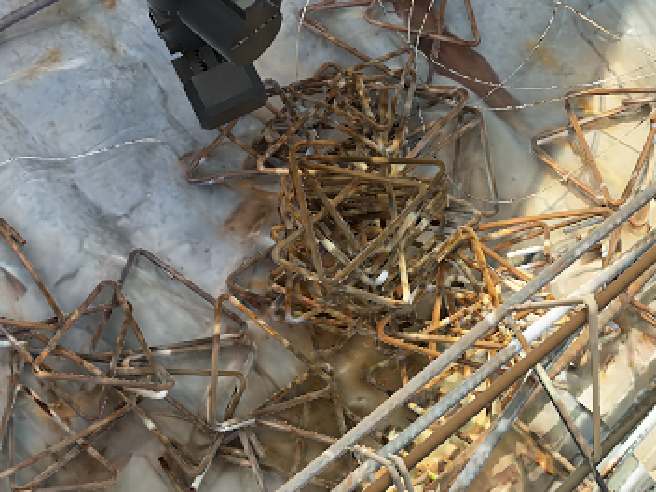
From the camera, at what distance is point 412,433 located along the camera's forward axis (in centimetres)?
164.4

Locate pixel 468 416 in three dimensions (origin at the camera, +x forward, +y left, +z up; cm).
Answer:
(152.7, -9.9, -12.0)

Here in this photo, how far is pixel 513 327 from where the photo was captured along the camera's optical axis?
1.685 meters

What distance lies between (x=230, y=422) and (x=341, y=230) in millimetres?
179

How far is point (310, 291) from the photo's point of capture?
1777 millimetres

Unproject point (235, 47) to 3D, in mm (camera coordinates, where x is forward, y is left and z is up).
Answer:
(1704, 72, 156)

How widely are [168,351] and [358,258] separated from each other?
18.8 centimetres

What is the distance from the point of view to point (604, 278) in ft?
5.625

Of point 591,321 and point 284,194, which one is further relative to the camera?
point 284,194

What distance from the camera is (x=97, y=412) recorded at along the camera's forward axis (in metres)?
1.746

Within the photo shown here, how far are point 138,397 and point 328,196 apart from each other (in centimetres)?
23.0

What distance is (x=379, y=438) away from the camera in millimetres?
1776

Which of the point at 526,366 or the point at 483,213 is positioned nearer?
the point at 526,366

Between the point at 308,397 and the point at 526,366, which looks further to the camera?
the point at 308,397

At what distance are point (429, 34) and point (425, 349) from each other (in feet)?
1.160

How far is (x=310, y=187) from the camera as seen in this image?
6.002ft

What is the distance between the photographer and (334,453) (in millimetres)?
1654
